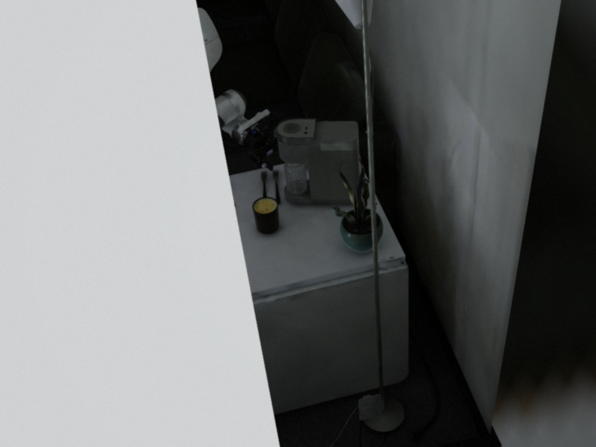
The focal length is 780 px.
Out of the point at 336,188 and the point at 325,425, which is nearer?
the point at 336,188

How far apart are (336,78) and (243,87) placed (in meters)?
0.720

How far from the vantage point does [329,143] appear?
102.57 inches

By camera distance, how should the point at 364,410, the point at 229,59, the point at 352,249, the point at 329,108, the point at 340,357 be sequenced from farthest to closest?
the point at 229,59 → the point at 329,108 → the point at 340,357 → the point at 352,249 → the point at 364,410

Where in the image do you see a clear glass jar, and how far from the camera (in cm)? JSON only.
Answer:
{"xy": [298, 178], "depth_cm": 275.1}

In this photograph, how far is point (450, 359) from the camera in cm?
305.3

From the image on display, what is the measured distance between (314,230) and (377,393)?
0.740 meters

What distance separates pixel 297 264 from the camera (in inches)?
102.36

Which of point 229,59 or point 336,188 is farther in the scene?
point 229,59

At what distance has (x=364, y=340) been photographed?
277.2cm

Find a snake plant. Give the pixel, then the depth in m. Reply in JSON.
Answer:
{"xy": [357, 231], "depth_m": 2.553}

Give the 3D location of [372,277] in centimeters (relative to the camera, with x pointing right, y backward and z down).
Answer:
(24.7, -257.9, 17.8)

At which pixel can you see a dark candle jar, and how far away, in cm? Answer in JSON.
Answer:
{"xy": [261, 210], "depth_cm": 266.5}

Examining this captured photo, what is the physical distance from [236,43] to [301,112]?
0.756 meters

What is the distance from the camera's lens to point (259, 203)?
2691mm

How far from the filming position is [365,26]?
6.158 ft

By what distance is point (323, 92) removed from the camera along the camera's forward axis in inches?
129.60

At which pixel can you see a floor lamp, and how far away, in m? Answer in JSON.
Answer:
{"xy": [391, 412], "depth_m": 2.917}

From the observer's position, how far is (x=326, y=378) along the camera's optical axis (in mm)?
2859

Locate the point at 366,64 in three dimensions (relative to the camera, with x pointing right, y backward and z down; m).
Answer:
(0.172, -1.945, -0.396)

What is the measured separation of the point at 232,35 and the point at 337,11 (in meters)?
0.614
